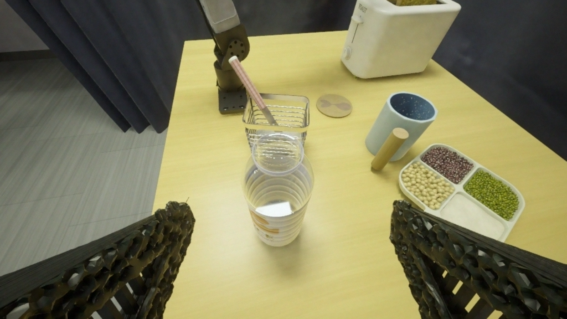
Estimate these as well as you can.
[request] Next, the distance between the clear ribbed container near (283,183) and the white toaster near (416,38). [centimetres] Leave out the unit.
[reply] 56.6
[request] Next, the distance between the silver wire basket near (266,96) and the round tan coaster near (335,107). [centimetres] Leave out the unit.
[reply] 20.8
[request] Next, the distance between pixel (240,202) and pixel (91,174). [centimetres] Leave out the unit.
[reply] 141.4
